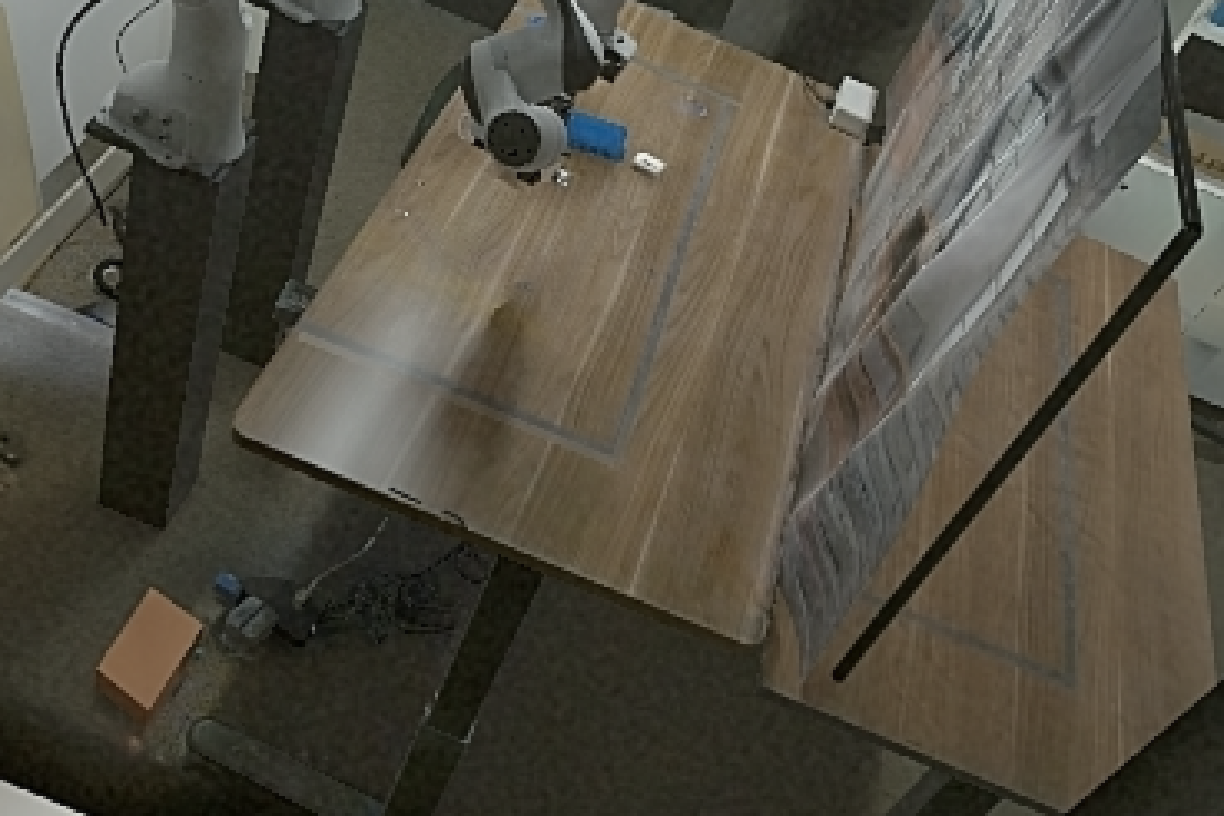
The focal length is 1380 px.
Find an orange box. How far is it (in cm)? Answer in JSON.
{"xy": [154, 658], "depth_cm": 241.4}
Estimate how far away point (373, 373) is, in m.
1.904
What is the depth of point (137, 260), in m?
2.233
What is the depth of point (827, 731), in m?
2.811
